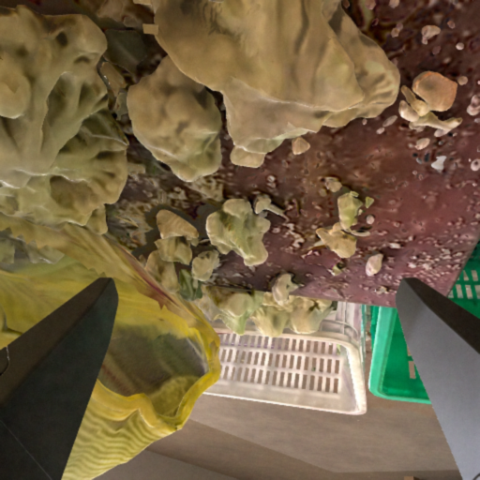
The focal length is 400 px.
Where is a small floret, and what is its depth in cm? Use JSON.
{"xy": [350, 212], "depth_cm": 31.8}
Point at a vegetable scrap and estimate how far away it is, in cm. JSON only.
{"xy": [183, 255], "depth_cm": 39.9}
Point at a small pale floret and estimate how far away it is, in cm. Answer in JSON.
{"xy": [248, 243], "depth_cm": 36.3}
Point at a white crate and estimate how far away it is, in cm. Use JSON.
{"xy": [348, 396], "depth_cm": 81.6}
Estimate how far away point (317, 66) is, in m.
0.18
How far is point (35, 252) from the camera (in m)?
0.45
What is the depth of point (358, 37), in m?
0.22
